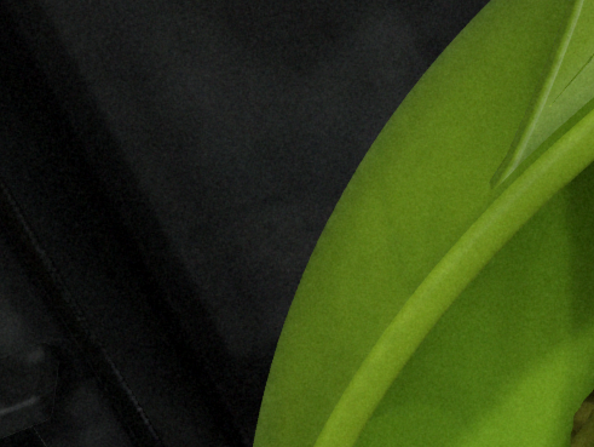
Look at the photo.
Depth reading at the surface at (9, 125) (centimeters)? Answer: The z-distance from the camera to the surface at (9, 125) is 34.8 centimeters.
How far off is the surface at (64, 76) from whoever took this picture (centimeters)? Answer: Along the camera's viewing axis, the surface at (64, 76) is 38.9 centimeters out.
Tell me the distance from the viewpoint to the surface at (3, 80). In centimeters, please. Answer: Along the camera's viewing axis, the surface at (3, 80) is 36.2 centimeters out.
